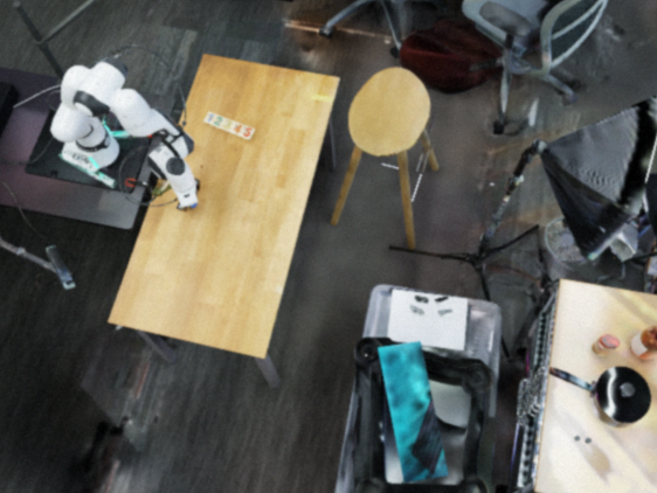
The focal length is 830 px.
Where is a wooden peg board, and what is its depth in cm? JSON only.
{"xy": [244, 133], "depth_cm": 335.9}
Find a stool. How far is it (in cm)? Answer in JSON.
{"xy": [375, 111], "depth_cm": 334.8}
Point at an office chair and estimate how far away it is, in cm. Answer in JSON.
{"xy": [505, 9], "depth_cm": 359.5}
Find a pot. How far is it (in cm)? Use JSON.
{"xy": [576, 381], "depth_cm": 259.5}
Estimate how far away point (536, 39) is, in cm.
375.7
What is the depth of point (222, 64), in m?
3.533
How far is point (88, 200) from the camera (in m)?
3.272
